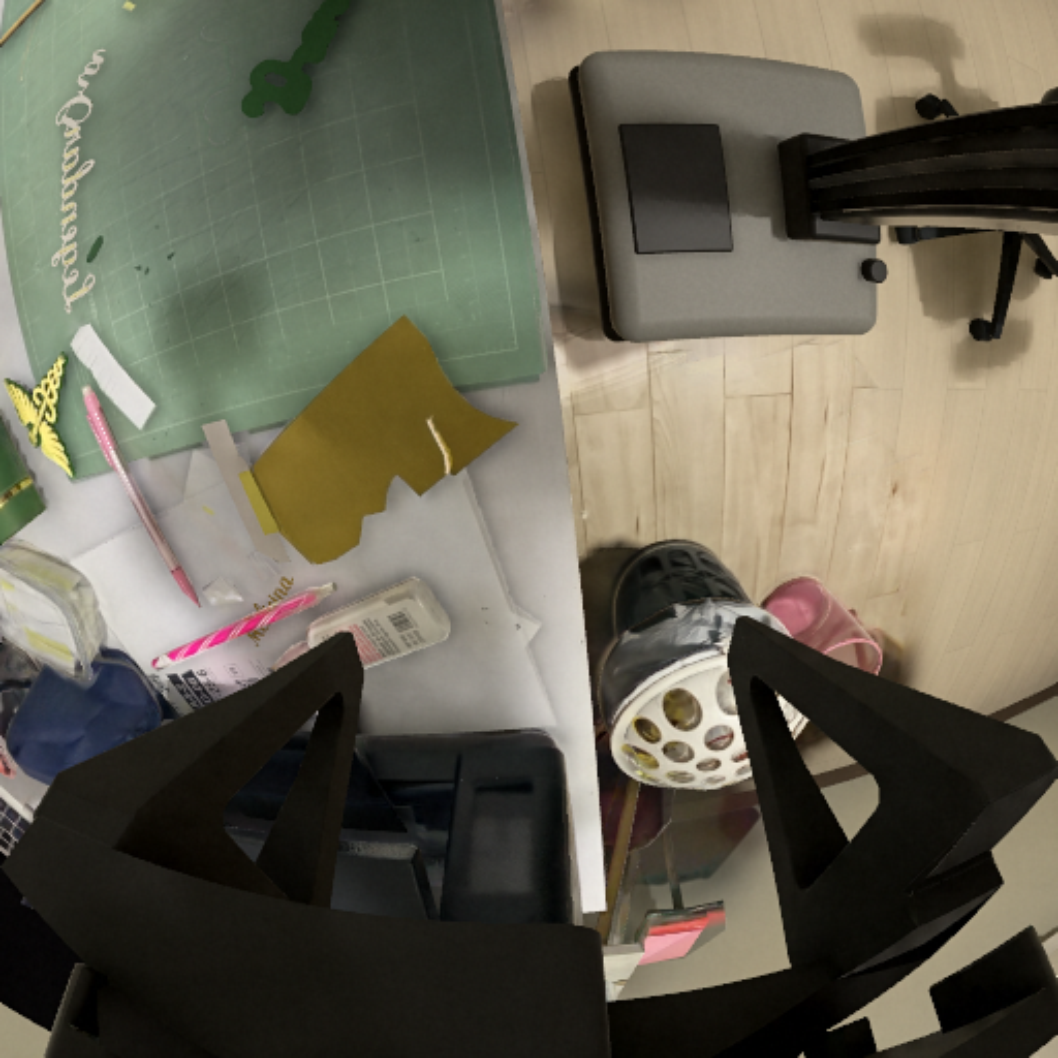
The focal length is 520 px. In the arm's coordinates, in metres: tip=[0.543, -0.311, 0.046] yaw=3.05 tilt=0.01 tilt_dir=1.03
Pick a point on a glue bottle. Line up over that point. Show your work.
Glue bottle: at (387, 627)
Going straight down, the gripper lands at: (537, 448)
Offset right in the image ≈ -0.082 m
Offset up in the image ≈ -0.085 m
Image right, in the arm's axes = (cos(yaw), sin(yaw)) = (cos(3.05), sin(3.05)) = (-0.996, 0.091)
Image up, in the arm's axes = (-sin(yaw), cos(yaw)) = (-0.091, -0.996)
Move = offset right * image right + offset up * image up = -0.082 * (-0.996, 0.091) + (-0.085) * (-0.091, -0.996) = (0.089, 0.077) m
New position = tip + move = (0.543, -0.311) + (0.089, 0.077) = (0.632, -0.234) m
Length of the move = sqrt(0.089^2 + 0.077^2) = 0.118 m
Lined up before moving (within 0.02 m)? 0.118 >= 0.02, so no
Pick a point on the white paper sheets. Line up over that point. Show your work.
White paper sheets: at (470, 579)
Going straight down, the gripper lands at: (537, 448)
Offset right in the image ≈ -0.037 m
Offset up in the image ≈ -0.069 m
Image right, in the arm's axes = (cos(yaw), sin(yaw)) = (cos(3.05), sin(3.05)) = (-0.996, 0.091)
Image up, in the arm's axes = (-sin(yaw), cos(yaw)) = (-0.091, -0.996)
Move = offset right * image right + offset up * image up = -0.037 * (-0.996, 0.091) + (-0.069) * (-0.091, -0.996) = (0.043, 0.065) m
New position = tip + move = (0.543, -0.311) + (0.043, 0.065) = (0.586, -0.246) m
Length of the move = sqrt(0.043^2 + 0.065^2) = 0.078 m
Lined up before moving (within 0.02 m)? 0.078 >= 0.02, so no
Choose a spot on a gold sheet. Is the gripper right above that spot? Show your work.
Gold sheet: at (348, 457)
Going straight down, the gripper lands at: (537, 448)
Offset right in the image ≈ -0.089 m
Offset up in the image ≈ 0.003 m
Image right, in the arm's axes = (cos(yaw), sin(yaw)) = (cos(3.05), sin(3.05)) = (-0.996, 0.091)
Image up, in the arm's axes = (-sin(yaw), cos(yaw)) = (-0.091, -0.996)
Move = offset right * image right + offset up * image up = -0.089 * (-0.996, 0.091) + 0.003 * (-0.091, -0.996) = (0.088, -0.011) m
New position = tip + move = (0.543, -0.311) + (0.088, -0.011) = (0.631, -0.322) m
Length of the move = sqrt(0.088^2 + (-0.011)^2) = 0.089 m
Lined up (within 0.02 m)? 0.089 >= 0.02, so no
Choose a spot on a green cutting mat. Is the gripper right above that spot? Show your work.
Green cutting mat: at (370, 184)
Going straight down, the gripper lands at: (537, 448)
Offset right in the image ≈ -0.064 m
Offset up in the image ≈ 0.124 m
Image right, in the arm's axes = (cos(yaw), sin(yaw)) = (cos(3.05), sin(3.05)) = (-0.996, 0.091)
Image up, in the arm's axes = (-sin(yaw), cos(yaw)) = (-0.091, -0.996)
Move = offset right * image right + offset up * image up = -0.064 * (-0.996, 0.091) + 0.124 * (-0.091, -0.996) = (0.052, -0.129) m
New position = tip + move = (0.543, -0.311) + (0.052, -0.129) = (0.595, -0.440) m
Length of the move = sqrt(0.052^2 + (-0.129)^2) = 0.139 m
Lined up (within 0.02 m)? 0.139 >= 0.02, so no
